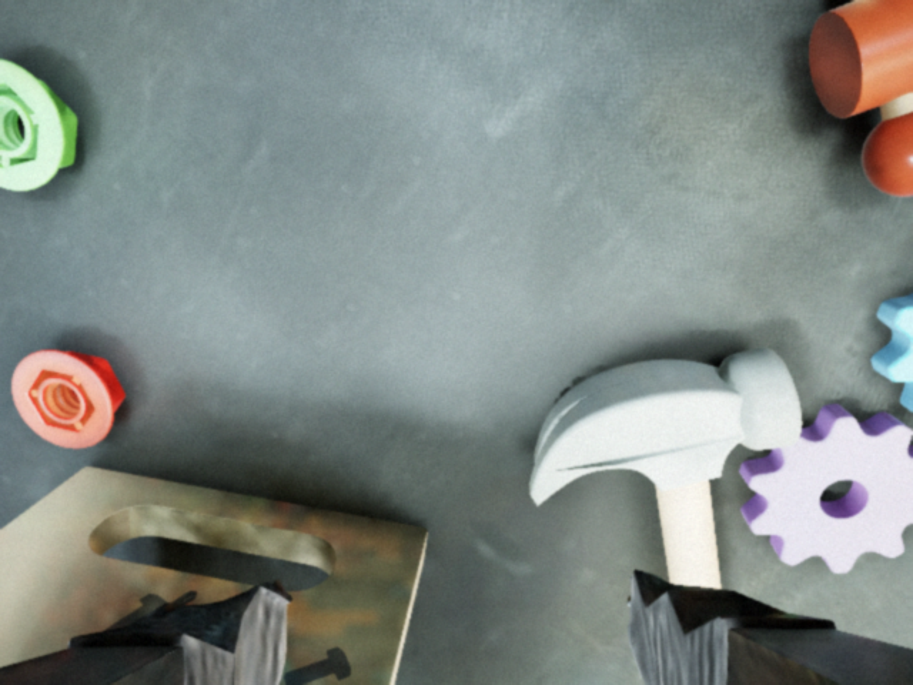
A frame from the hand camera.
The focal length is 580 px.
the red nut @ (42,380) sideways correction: left by 13.7 cm
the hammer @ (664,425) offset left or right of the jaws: right by 5.4 cm
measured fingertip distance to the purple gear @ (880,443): 13.9 cm
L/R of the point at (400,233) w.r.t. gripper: left
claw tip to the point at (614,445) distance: 7.6 cm
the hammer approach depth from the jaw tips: 6.0 cm
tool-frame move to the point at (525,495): right by 2.2 cm, down by 2.6 cm and forward by 9.7 cm
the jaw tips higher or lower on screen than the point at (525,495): lower
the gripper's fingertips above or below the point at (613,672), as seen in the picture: above
